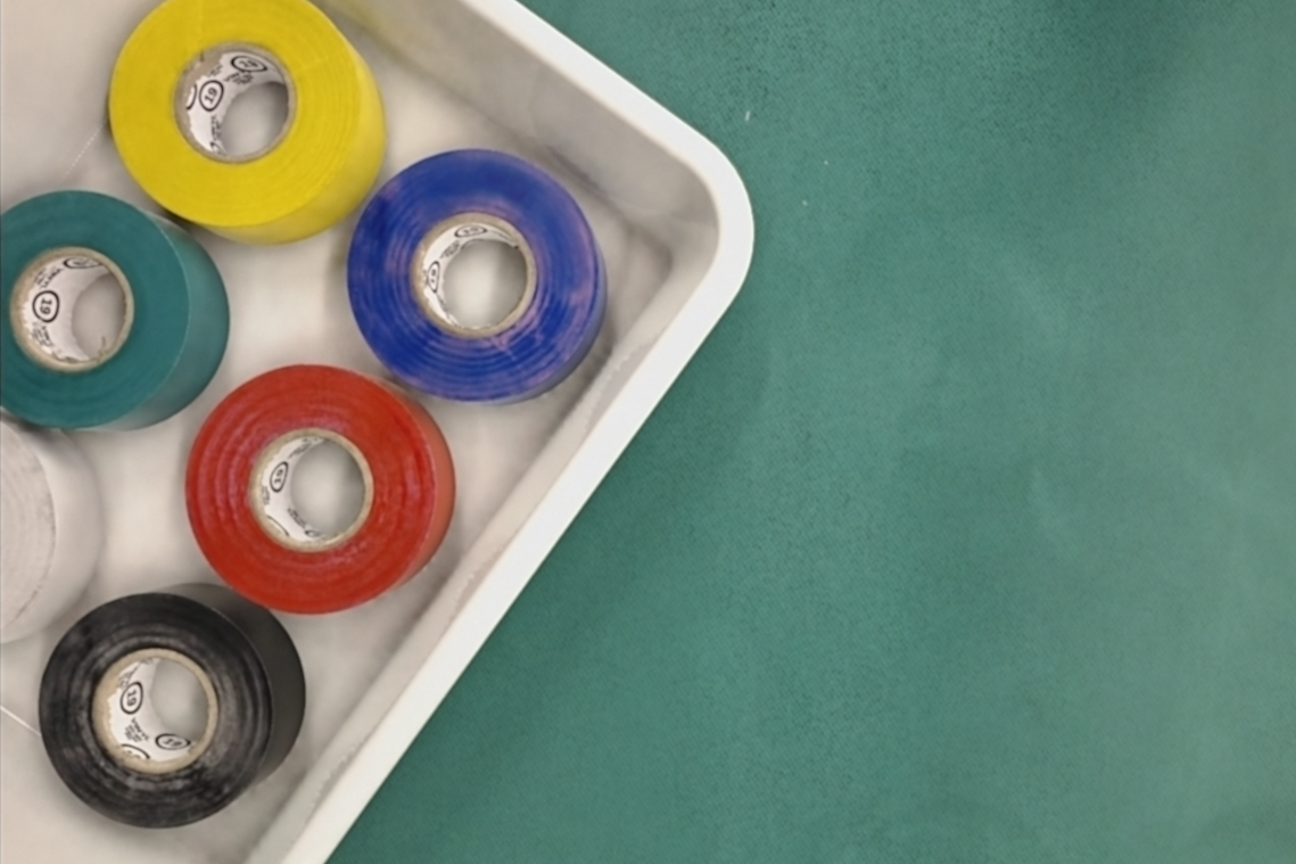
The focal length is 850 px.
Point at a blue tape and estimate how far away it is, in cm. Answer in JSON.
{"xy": [464, 192], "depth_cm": 25.3}
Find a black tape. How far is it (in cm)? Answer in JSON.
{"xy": [147, 778], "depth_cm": 25.3}
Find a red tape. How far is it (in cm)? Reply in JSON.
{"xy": [236, 449], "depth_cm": 25.2}
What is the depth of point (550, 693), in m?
0.275
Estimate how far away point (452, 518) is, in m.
0.272
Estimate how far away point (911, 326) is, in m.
0.275
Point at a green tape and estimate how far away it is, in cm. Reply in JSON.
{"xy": [165, 312], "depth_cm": 25.2}
